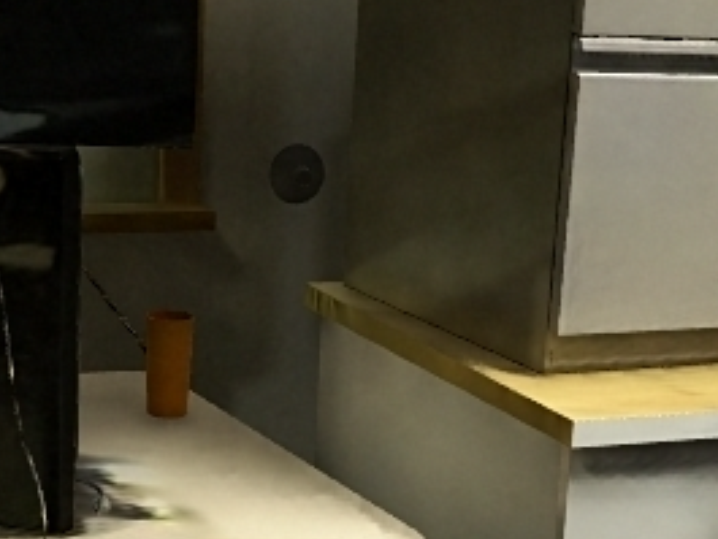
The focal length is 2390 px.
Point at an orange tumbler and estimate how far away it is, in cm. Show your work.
Location: (172, 358)
Opposite edges: (169, 312), (169, 419)
Span in the image = 419 - 312 = 107 px
Physical span: about 13.2 cm
Depth = focal length * physical span / span in the image = 2390 * 13.2 / 107 = 294.8 cm
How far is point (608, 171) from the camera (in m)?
2.429
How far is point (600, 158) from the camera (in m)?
2.419
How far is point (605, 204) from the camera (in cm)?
244.0
